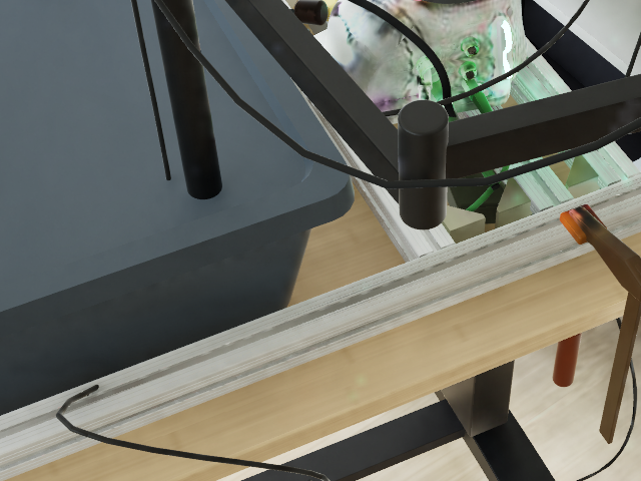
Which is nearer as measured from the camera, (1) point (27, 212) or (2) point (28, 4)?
(1) point (27, 212)

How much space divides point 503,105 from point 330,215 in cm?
38.2

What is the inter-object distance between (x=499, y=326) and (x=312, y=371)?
17.3cm

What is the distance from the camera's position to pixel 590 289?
1.273 meters

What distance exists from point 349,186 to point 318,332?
0.144 metres

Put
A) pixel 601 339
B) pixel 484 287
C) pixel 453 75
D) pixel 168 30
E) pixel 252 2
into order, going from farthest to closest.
1. pixel 601 339
2. pixel 453 75
3. pixel 484 287
4. pixel 168 30
5. pixel 252 2

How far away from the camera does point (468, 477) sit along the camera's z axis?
1.972 metres

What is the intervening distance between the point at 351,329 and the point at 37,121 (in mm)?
322

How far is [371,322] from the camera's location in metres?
1.236

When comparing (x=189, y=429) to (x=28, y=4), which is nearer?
(x=189, y=429)

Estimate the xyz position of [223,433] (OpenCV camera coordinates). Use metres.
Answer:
(-0.082, 0.163, 1.181)

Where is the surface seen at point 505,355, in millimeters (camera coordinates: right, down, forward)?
(165, 102, 1240)

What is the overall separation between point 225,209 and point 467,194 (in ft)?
0.991

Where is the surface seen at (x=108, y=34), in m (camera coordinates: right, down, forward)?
(-0.192, -0.186, 1.266)

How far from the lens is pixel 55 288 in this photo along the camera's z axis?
105.7 centimetres

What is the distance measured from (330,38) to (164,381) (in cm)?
39.7

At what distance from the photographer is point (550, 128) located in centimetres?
70.0

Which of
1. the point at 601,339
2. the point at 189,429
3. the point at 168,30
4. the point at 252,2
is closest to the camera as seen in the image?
the point at 252,2

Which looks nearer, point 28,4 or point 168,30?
point 168,30

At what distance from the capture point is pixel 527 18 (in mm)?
2309

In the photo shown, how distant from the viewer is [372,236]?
1.323 meters

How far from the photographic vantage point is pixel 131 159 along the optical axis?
1.158 metres

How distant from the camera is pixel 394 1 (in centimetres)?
130.9
